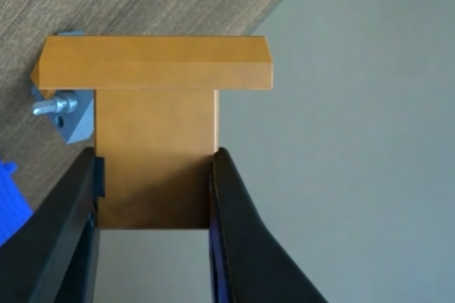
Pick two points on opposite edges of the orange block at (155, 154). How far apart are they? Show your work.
Real span ≈ 4.4 cm
Endpoints: (155, 36), (155, 230)
Span in the image = 230 - 36 = 194 px
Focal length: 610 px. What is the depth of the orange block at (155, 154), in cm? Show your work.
Distance from the camera = focal length × real span / span in the image = 610 × 4.4 / 194 = 13.8 cm
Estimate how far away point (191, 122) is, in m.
0.136
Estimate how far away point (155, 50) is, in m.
0.135
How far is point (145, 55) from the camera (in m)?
0.135
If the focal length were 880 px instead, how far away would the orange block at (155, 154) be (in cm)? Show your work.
Distance from the camera = focal length × real span / span in the image = 880 × 4.4 / 194 = 20.0 cm
